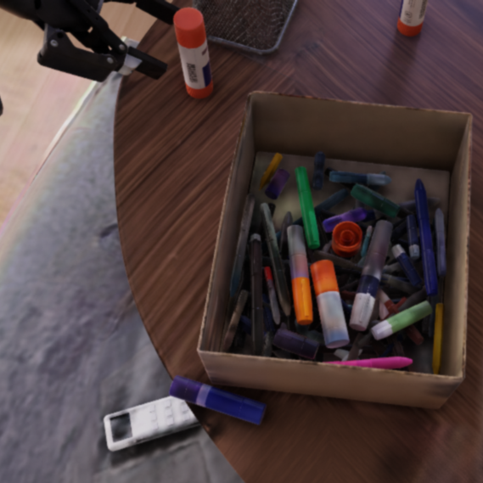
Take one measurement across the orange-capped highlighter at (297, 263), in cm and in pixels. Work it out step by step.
Physical span ≈ 9.0 cm
Edge pixels: (293, 224), (305, 324)
Span in the image = √((305 − 293)² + (324 − 224)²) = 101 px
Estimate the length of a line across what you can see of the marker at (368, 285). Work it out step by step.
Physical span ≈ 10.2 cm
Edge pixels: (356, 330), (386, 220)
Span in the image = √((386 − 356)² + (330 − 220)²) = 114 px
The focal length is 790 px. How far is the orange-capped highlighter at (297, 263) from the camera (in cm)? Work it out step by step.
Distance from the camera = focal length × physical span / span in the image = 790 × 9.0 / 101 = 70.4 cm
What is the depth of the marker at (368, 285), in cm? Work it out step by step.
Distance from the camera = focal length × physical span / span in the image = 790 × 10.2 / 114 = 70.7 cm
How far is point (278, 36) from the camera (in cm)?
83.8
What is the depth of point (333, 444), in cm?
66.4
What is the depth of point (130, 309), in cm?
122.2
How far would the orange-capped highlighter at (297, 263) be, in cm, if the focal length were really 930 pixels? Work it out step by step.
Distance from the camera = focal length × physical span / span in the image = 930 × 9.0 / 101 = 82.9 cm
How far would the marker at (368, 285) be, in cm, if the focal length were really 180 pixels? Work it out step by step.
Distance from the camera = focal length × physical span / span in the image = 180 × 10.2 / 114 = 16.1 cm
